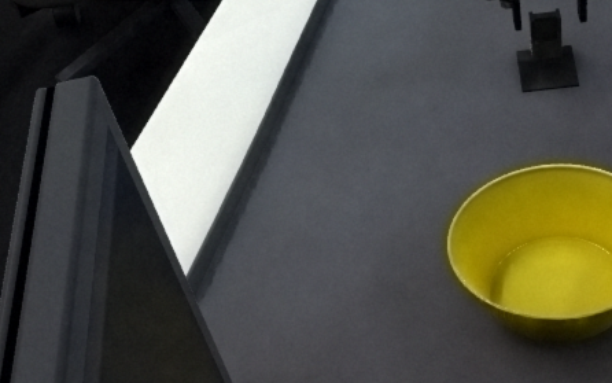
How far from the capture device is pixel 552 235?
41.00 inches

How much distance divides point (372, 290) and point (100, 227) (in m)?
0.597

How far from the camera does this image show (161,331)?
52.0 centimetres

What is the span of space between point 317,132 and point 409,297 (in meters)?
0.253

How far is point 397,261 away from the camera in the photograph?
1.061m

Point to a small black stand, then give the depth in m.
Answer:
[552, 65], 1.219 m

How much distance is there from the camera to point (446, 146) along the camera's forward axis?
1.164 meters

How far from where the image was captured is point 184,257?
111.7 centimetres

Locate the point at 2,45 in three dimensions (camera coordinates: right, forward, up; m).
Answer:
(-0.704, 2.818, 0.337)

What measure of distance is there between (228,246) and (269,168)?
11.0 centimetres

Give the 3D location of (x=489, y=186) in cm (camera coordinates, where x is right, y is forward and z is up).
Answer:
(15.8, 101.7, 0.5)

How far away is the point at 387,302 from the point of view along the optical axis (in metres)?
1.027

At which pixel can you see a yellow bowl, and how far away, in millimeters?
(511,236), 1036 millimeters

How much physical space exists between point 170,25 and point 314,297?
71.21 inches

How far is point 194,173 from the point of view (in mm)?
1203

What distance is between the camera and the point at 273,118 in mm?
1230
